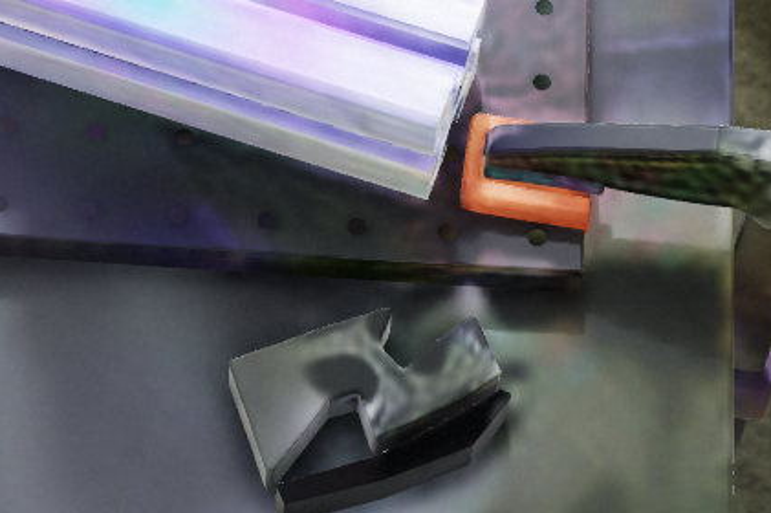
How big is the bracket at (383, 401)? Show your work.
True span ~ 7.1 cm
Endpoints: (251, 448), (496, 363)
Span in pixels = sqrt((496 - 251)**2 + (448 - 363)**2) = 259 px
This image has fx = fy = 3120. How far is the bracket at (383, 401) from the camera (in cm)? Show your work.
Distance from the camera = focal length * true span / span in pixels = 3120 * 7.1 / 259 = 85.5 cm
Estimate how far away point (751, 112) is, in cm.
174.3
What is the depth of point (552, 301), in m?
0.871
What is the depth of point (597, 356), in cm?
86.3
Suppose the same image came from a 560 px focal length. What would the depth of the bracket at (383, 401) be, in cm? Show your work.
Distance from the camera = focal length * true span / span in pixels = 560 * 7.1 / 259 = 15.4 cm
